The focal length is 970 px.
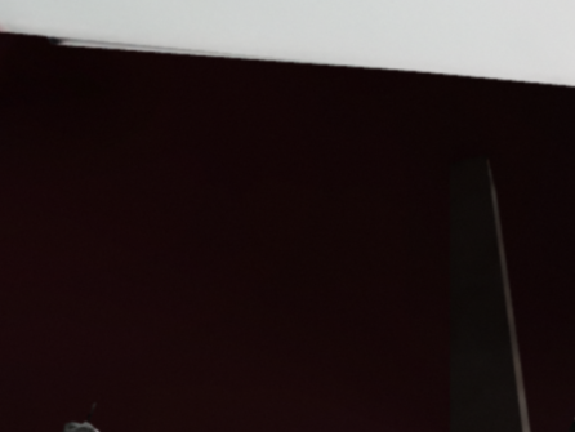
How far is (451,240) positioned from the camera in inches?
33.55

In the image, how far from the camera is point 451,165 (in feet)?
3.503

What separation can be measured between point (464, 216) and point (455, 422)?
36.0 cm

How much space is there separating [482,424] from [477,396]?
0.110 feet

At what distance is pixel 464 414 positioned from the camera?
57.5cm

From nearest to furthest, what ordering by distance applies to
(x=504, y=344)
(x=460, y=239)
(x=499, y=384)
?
1. (x=499, y=384)
2. (x=504, y=344)
3. (x=460, y=239)

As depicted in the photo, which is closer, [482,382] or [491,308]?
[482,382]

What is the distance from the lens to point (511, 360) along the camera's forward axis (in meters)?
0.619

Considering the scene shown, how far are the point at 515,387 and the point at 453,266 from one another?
0.219 meters

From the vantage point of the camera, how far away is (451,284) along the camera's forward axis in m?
0.762

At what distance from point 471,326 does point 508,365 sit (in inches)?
2.78

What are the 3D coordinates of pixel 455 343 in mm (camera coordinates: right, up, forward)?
(116, -88, 665)

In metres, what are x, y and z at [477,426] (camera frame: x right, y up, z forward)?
(0.111, -0.122, 0.559)

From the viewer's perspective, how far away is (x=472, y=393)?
59.5 cm

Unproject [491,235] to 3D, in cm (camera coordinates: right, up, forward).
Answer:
(17.7, -1.7, 83.5)

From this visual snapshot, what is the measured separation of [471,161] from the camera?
3.475ft

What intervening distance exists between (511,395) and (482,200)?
0.373 meters

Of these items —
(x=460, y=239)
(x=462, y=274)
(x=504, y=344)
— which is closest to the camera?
(x=504, y=344)

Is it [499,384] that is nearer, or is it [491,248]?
[499,384]

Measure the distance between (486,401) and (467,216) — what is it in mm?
341

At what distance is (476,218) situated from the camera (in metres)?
0.886

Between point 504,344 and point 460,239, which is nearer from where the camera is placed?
point 504,344

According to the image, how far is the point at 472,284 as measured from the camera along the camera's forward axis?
2.460 ft
